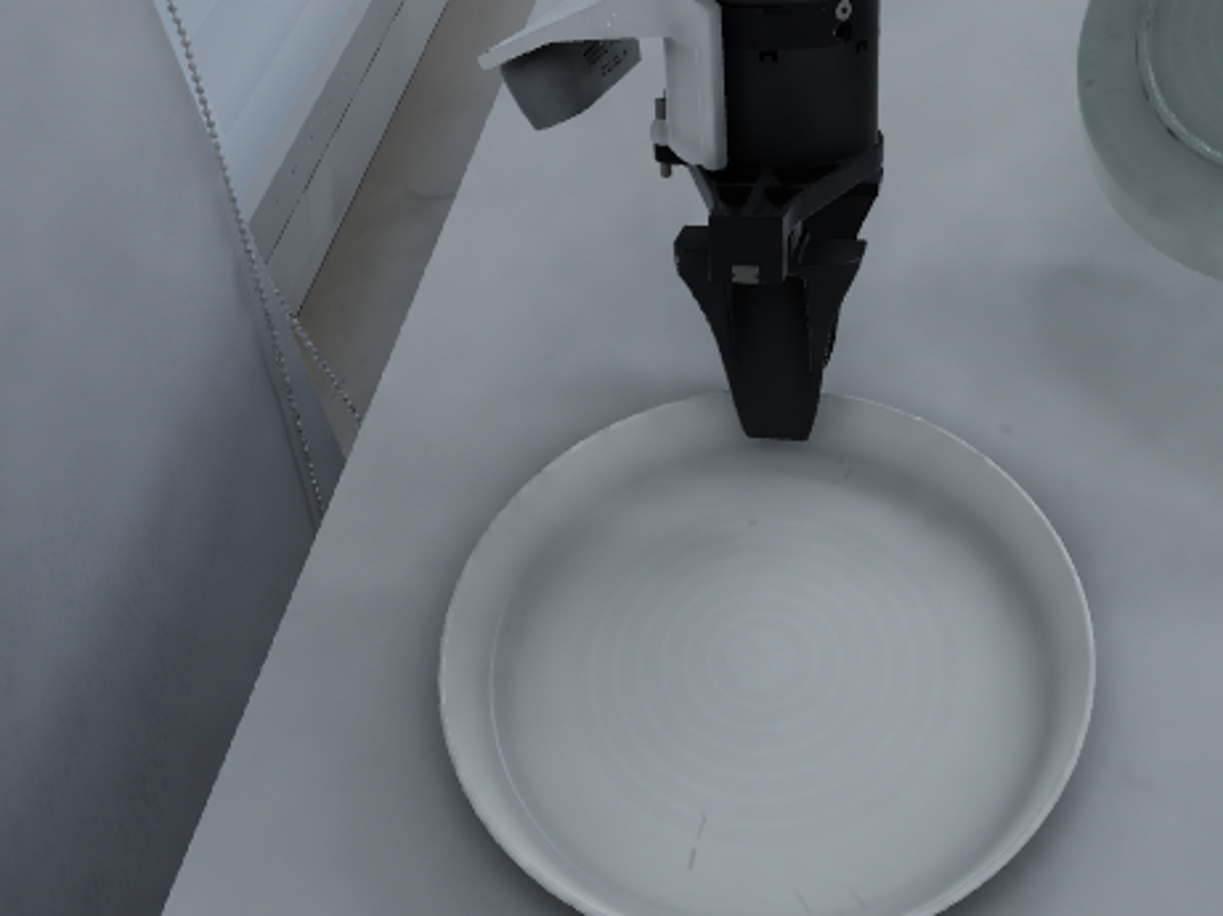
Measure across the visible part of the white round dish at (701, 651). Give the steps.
True size ≈ 18.5 cm
Edges: (438, 674), (1095, 674)
Size in pixels = 1095 − 438 = 657 px
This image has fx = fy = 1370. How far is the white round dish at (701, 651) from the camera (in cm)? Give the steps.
Depth = focal length × true size / size in pixels = 1370 × 18.5 / 657 = 38.6 cm
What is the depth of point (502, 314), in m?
0.534
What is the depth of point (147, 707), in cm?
62.3
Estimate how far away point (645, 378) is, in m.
0.500
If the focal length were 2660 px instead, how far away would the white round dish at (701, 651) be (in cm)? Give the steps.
Depth = focal length × true size / size in pixels = 2660 × 18.5 / 657 = 74.9 cm
